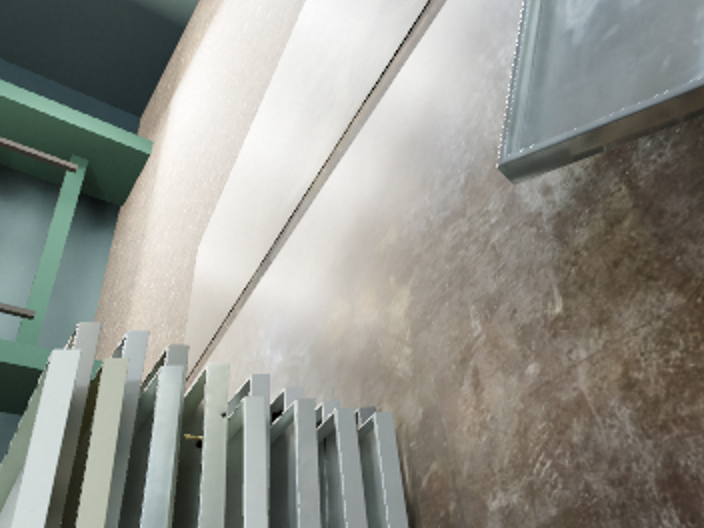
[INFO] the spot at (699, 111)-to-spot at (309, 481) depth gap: 14.8 in
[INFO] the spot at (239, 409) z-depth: 36.0 in
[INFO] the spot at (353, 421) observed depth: 35.3 in
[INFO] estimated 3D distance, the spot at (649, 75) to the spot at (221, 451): 23.9 in
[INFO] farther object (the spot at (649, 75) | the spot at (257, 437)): the spot at (257, 437)
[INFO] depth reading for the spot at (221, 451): 31.6 in
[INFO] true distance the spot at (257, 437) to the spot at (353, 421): 4.9 in
